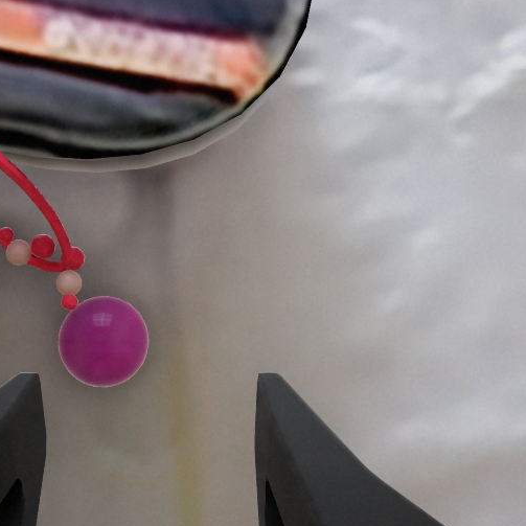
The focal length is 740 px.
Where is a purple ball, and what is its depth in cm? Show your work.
Location: (96, 353)
Opposite edges: (103, 295), (103, 386)
Span in pixels = 386 − 295 = 91 px
Actual span ≈ 1.9 cm
Depth = focal length × actual span ÷ span in pixels = 740 × 1.9 ÷ 91 = 15.5 cm
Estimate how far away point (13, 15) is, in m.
0.13
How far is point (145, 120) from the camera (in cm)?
12.6
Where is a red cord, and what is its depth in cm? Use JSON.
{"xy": [69, 283], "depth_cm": 13.9}
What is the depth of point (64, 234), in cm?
13.8
